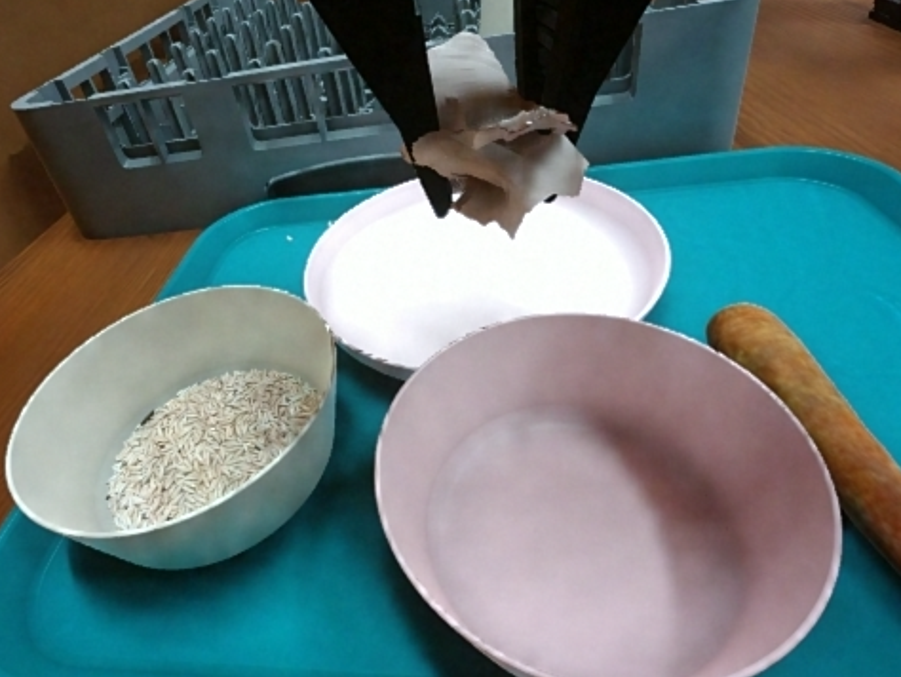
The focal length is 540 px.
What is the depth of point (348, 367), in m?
0.263
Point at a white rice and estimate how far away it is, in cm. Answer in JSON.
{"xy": [210, 464], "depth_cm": 21.4}
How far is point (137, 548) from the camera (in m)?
0.165
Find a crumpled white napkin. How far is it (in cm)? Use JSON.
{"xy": [506, 162], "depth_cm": 11.7}
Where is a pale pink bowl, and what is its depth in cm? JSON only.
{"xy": [605, 573], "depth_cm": 17.0}
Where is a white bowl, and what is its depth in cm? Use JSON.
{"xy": [67, 442], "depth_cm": 21.5}
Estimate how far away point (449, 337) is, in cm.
26.4
